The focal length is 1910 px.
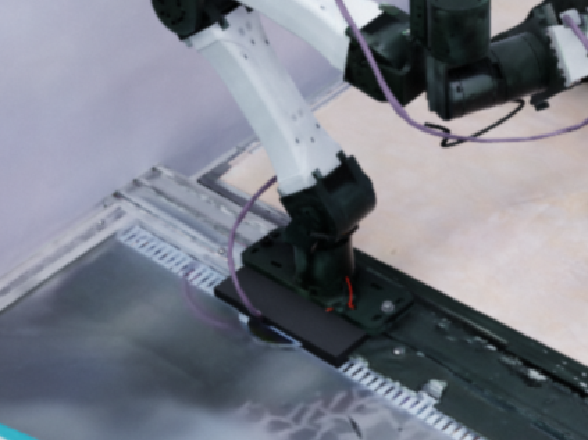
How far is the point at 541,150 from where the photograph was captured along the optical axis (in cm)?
224.9

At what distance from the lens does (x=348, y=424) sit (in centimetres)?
191.9

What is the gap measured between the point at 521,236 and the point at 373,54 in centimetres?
42.5

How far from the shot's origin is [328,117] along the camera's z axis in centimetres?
234.2

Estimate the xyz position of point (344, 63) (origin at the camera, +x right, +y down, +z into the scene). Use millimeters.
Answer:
(48, -149, 1813)

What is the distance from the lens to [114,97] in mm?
2180

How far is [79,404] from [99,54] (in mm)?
409

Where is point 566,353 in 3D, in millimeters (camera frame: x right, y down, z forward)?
(278, 136, 1970)

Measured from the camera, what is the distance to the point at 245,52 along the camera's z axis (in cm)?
193.3

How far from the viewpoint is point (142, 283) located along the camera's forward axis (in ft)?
6.926

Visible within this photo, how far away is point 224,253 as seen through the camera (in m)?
2.141

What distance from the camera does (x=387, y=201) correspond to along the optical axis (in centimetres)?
219.7

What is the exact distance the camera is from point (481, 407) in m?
1.916

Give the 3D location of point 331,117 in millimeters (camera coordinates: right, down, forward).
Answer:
(46, -126, 2341)
